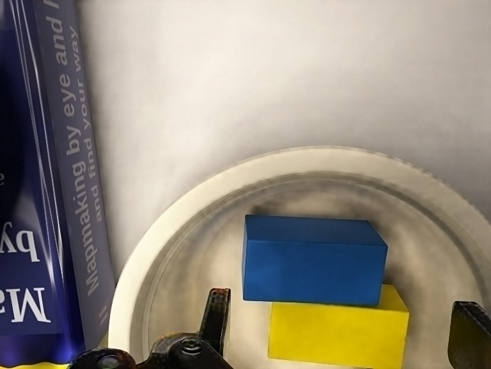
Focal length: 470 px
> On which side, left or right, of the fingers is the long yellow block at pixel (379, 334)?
right
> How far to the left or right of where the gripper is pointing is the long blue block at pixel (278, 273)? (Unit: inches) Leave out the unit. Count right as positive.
-0.7
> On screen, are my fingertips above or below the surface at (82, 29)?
Below
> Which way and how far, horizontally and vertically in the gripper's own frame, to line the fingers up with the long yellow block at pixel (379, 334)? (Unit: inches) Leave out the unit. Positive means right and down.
1.0, 0.9
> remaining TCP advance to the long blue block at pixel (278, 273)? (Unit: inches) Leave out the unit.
1.1
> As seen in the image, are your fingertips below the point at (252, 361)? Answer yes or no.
No
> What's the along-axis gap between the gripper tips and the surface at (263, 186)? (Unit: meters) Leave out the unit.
0.011
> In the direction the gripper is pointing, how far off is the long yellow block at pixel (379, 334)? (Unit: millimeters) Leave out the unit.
29
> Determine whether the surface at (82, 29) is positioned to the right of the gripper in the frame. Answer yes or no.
No
